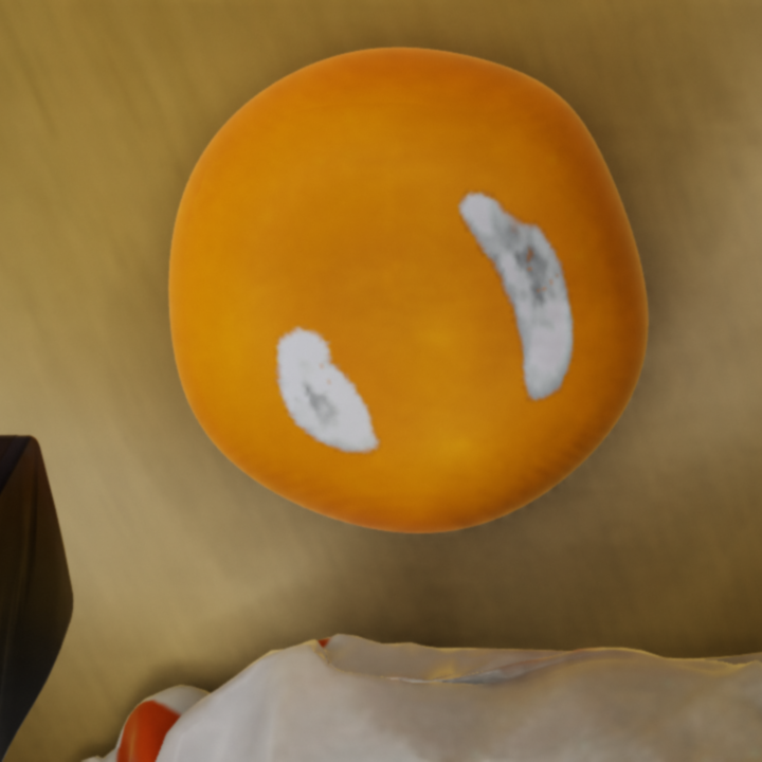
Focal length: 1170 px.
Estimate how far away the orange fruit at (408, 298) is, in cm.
17.3
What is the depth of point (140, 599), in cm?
23.4
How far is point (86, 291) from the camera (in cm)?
21.8
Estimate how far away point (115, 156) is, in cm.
21.1
